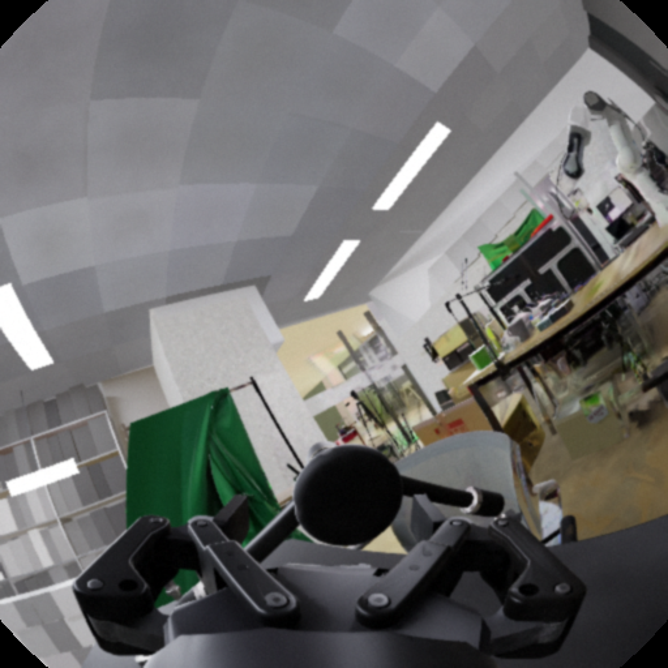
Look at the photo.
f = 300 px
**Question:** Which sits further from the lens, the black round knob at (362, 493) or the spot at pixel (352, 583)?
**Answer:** black round knob at (362, 493)

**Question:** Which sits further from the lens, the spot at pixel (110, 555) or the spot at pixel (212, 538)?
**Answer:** spot at pixel (212, 538)

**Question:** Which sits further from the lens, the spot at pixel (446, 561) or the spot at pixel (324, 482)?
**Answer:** spot at pixel (324, 482)

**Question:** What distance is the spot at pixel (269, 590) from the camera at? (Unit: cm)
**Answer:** 5.7

